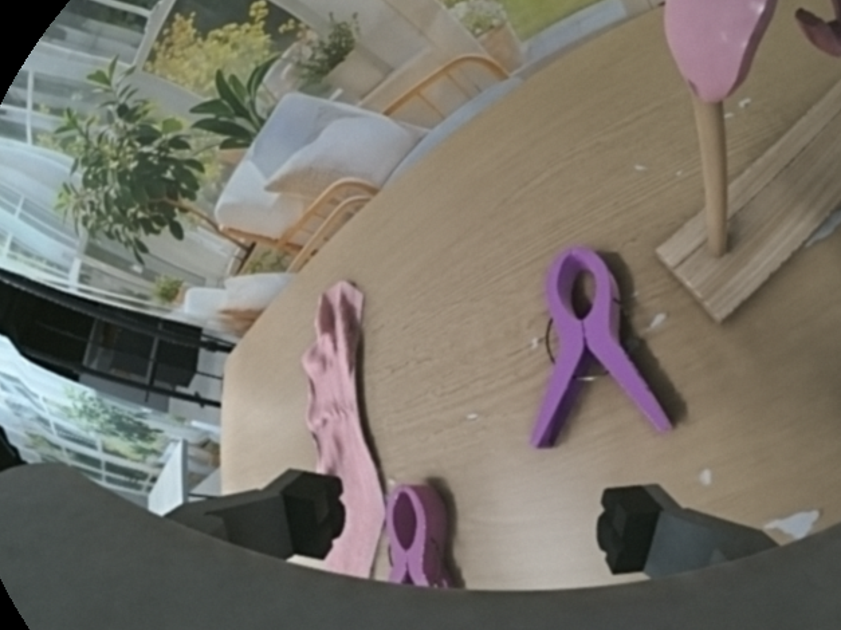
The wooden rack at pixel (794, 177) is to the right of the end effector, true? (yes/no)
Yes
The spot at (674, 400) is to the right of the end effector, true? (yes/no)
Yes
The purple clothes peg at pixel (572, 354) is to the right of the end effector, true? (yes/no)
Yes
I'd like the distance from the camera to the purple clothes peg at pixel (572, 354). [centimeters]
23.7 cm
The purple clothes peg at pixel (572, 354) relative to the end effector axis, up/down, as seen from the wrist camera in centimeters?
Up by 2.5 cm
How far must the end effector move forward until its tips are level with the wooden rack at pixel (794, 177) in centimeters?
10.5 cm
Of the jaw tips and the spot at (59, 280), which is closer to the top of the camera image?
The spot at (59, 280)
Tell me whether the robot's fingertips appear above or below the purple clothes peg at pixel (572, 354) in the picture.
Below
